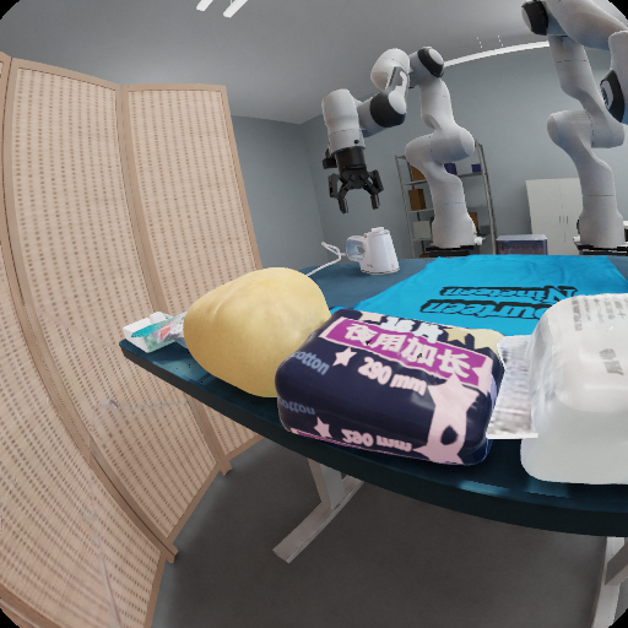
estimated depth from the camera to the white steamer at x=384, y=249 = 66.8cm.
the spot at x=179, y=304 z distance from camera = 102.8cm.
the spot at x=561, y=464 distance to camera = 8.4cm.
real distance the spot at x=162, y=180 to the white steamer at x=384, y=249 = 84.4cm.
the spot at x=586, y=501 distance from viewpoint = 8.0cm.
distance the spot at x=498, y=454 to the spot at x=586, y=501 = 6.3cm.
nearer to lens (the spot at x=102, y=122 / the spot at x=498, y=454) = The spot at x=498, y=454.
